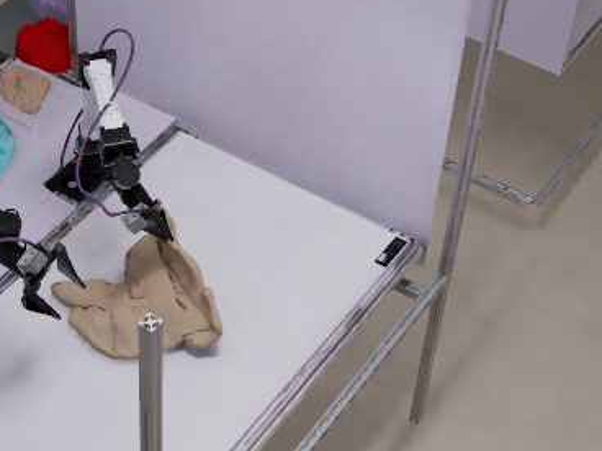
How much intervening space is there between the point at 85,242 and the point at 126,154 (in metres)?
0.38

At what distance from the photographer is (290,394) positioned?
352.6cm

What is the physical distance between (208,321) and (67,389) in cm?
35.8

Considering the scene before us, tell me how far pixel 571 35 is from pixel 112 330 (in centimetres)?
168.4

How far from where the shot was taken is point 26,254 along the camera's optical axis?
3.18 meters

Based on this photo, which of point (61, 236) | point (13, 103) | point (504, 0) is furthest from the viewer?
point (13, 103)

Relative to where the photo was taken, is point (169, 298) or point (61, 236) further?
point (61, 236)

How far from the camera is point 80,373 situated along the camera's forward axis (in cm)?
350.4

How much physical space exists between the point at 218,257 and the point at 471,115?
715 millimetres

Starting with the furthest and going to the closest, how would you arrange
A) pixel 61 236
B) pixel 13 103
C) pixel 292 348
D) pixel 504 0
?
pixel 13 103 > pixel 61 236 > pixel 292 348 > pixel 504 0

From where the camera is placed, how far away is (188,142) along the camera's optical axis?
13.415 ft

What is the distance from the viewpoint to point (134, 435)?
3.39 metres

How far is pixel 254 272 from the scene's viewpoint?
12.366 feet

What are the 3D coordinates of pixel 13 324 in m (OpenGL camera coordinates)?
(-0.675, -0.232, -3.596)

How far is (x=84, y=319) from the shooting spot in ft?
11.73

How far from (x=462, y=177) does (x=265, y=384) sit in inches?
28.33

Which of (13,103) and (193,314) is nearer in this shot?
(193,314)

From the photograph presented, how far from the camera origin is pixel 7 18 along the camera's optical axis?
4.42 metres

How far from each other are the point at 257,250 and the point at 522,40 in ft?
3.87

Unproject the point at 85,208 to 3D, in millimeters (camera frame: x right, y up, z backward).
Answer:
(-547, 44, -3905)

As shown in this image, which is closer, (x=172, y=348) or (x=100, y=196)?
(x=172, y=348)

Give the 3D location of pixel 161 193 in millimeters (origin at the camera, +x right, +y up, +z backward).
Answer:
(-359, 82, -3944)

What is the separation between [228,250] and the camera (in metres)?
3.81
